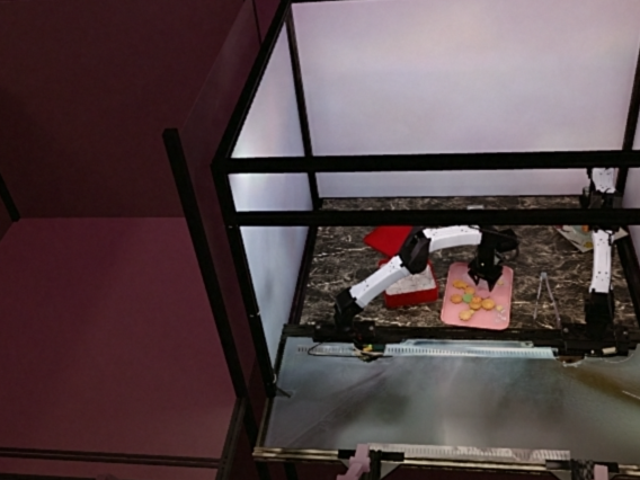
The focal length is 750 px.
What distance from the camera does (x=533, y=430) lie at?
7.090 ft

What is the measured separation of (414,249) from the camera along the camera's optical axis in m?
2.34

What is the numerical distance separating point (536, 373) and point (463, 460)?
391 millimetres

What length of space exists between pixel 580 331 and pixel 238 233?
1.17 m

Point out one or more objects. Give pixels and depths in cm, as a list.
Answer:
- red box (420,299): 258.7 cm
- tray (496,295): 258.2 cm

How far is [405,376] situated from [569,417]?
0.49m

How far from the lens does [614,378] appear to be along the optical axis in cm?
227.0

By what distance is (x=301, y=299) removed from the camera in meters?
2.74

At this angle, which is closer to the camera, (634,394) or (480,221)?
(480,221)

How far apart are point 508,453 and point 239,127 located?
1164mm

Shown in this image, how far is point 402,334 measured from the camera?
8.201 feet

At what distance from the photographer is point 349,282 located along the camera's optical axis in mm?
2718

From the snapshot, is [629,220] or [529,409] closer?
[629,220]

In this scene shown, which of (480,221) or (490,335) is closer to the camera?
(480,221)

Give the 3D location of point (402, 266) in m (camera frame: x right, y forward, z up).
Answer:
(0.260, 2.361, -0.083)

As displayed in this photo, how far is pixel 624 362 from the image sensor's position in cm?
231.0

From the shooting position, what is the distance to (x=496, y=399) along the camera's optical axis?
2.26 metres

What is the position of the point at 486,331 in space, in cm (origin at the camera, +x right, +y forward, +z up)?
(54.7, 248.0, -30.2)
